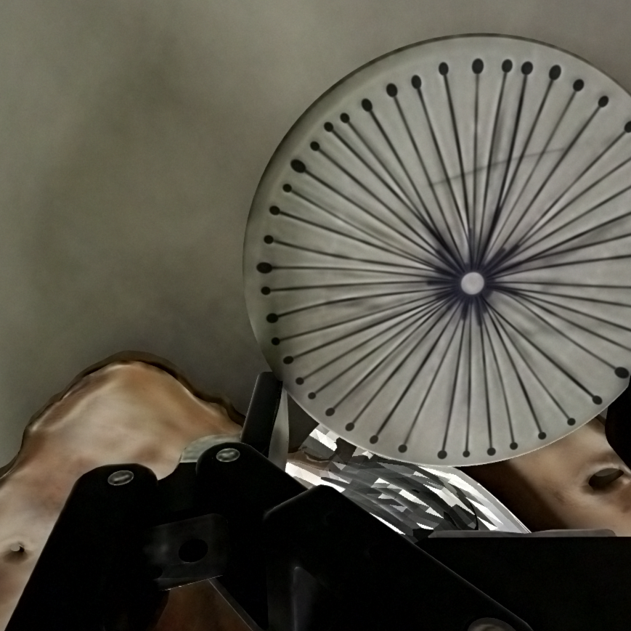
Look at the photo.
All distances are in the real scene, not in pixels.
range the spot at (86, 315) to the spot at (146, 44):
106 mm.
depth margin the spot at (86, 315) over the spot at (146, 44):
35 mm.
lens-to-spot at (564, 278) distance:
136 mm.
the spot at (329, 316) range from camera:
140 mm.
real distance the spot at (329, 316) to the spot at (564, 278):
55 mm.
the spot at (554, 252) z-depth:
134 mm.
